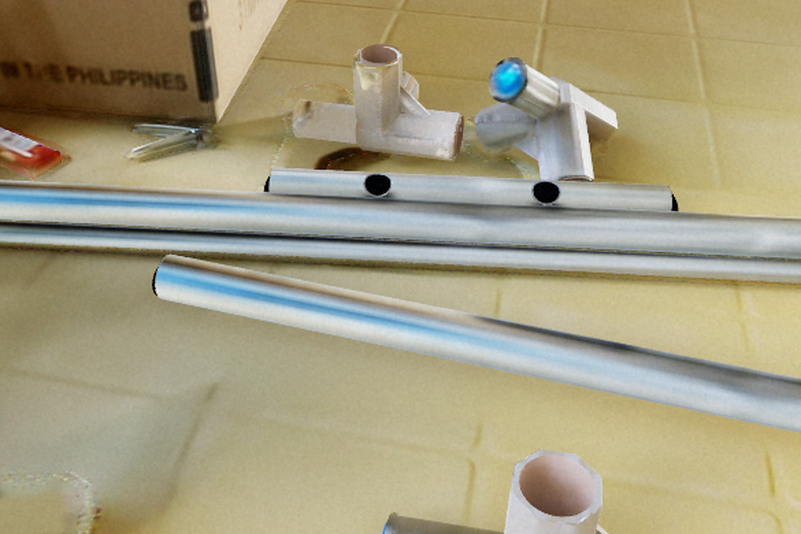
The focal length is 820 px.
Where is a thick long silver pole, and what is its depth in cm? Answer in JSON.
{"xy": [121, 201], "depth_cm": 41.0}
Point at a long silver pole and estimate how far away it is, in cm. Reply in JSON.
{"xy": [334, 318], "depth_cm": 35.0}
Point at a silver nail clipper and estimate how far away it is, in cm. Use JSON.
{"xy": [166, 141], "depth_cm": 46.7}
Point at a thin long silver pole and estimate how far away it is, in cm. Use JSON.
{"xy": [755, 273], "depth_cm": 38.7}
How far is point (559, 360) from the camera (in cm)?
33.0
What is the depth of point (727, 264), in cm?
38.8
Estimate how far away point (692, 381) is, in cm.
31.9
